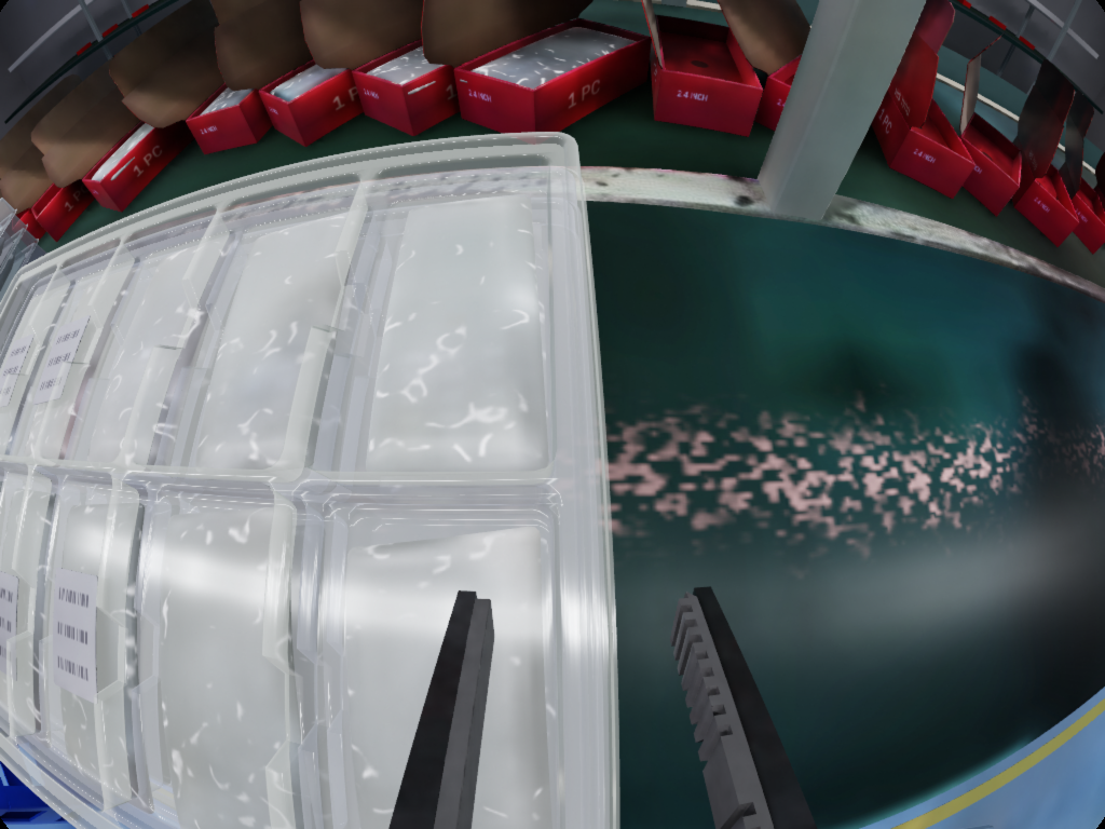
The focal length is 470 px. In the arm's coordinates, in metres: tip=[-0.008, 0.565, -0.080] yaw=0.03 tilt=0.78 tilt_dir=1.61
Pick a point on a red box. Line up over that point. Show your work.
Red box: pixel (723, 83)
Going straight down, the gripper lands at: (582, 617)
Offset right in the image ≈ 0.106 m
Offset up in the image ≈ 0.297 m
Image right, in the arm's axes = (cos(yaw), sin(yaw)) = (cos(0.03), sin(0.03)) = (1.000, 0.030)
Image up, in the arm's axes = (-sin(yaw), cos(yaw)) = (-0.030, 1.000)
Move = offset right × image right + offset up × image up = 0.106 × (1.000, 0.030) + 0.297 × (-0.030, 1.000) = (0.097, 0.300) m
Goal = tip + move = (-0.008, 0.565) + (0.097, 0.300) = (0.089, 0.865) m
Distance to move = √(0.097² + 0.300²) = 0.315 m
Lined up before moving (within 0.02 m)? 0.315 ≥ 0.02, so no
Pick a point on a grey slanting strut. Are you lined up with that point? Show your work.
Grey slanting strut: pixel (797, 166)
Going straight down, the gripper lands at: (582, 617)
Offset right in the image ≈ 0.126 m
Offset up in the image ≈ 0.206 m
Image right, in the arm's axes = (cos(yaw), sin(yaw)) = (cos(0.03), sin(0.03)) = (1.000, 0.030)
Image up, in the arm's axes = (-sin(yaw), cos(yaw)) = (-0.030, 1.000)
Move = offset right × image right + offset up × image up = 0.126 × (1.000, 0.030) + 0.206 × (-0.030, 1.000) = (0.120, 0.210) m
Goal = tip + move = (-0.008, 0.565) + (0.120, 0.210) = (0.112, 0.775) m
Distance to move = √(0.120² + 0.210²) = 0.242 m
Lined up (within 0.02 m)? 0.242 ≥ 0.02, so no
